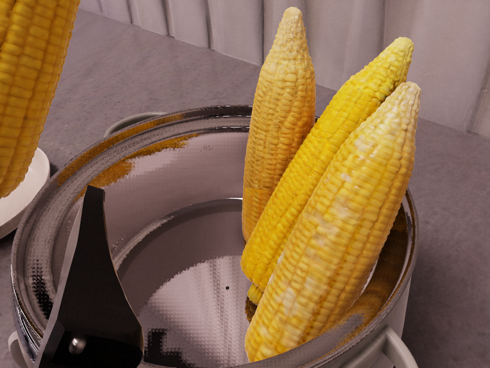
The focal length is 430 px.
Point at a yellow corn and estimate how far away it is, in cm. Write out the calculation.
Pixel: (367, 205)
Edges: (303, 209), (382, 247)
Span in the image = sqrt((382 - 303)**2 + (247 - 209)**2) = 88 px
Physical span ~ 4.8 cm
Distance from the camera = focal length * physical span / span in the image = 430 * 4.8 / 88 = 23.5 cm
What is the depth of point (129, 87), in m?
0.711
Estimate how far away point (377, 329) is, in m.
0.205
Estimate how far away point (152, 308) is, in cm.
32.0
